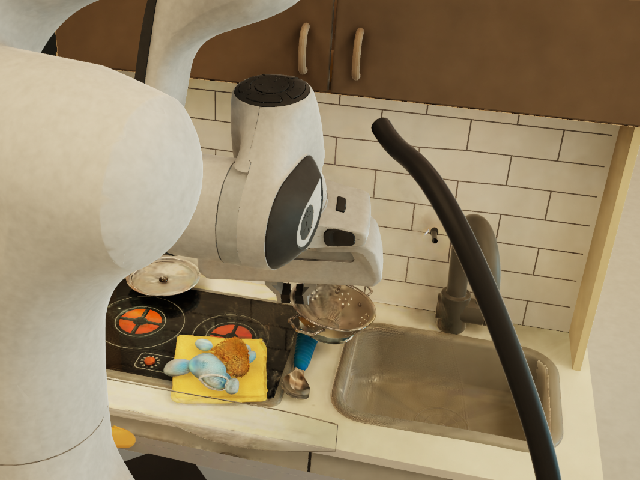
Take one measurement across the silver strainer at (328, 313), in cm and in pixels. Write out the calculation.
True span: about 9.3 cm
Endpoints: (296, 312), (375, 316)
Span in pixels = sqrt((375 - 296)^2 + (316 - 312)^2) = 79 px
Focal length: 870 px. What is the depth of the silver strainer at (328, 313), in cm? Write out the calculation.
Depth = focal length * true span / span in pixels = 870 * 9.3 / 79 = 102.4 cm
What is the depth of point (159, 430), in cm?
94.0
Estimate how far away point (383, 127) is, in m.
0.50
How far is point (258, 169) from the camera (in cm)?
74.4
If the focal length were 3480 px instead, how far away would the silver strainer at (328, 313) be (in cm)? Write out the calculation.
Depth = focal length * true span / span in pixels = 3480 * 9.3 / 79 = 409.7 cm
